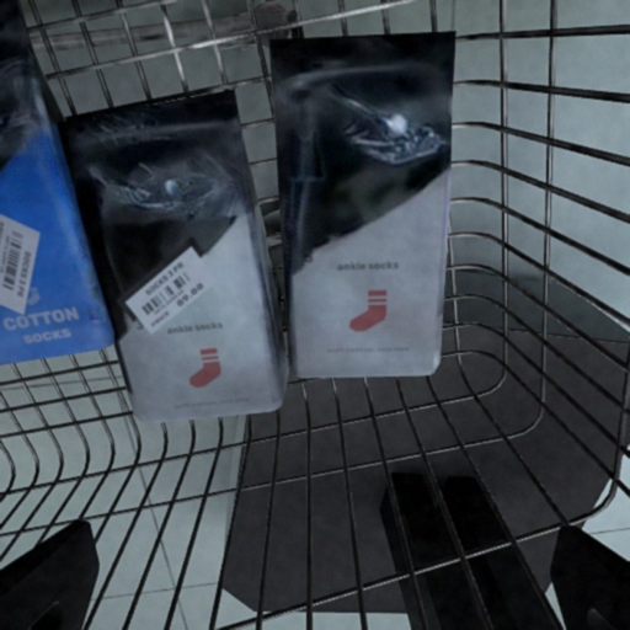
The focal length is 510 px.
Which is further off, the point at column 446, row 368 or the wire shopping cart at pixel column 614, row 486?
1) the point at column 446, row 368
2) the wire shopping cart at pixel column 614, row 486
1) the point at column 446, row 368
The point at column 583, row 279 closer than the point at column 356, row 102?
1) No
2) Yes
1) No
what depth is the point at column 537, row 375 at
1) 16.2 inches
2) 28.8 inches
2) 28.8 inches
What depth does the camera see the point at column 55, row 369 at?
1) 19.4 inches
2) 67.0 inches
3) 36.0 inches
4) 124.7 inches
3) 36.0 inches
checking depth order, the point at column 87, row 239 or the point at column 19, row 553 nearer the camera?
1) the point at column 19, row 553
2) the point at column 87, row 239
2) the point at column 87, row 239
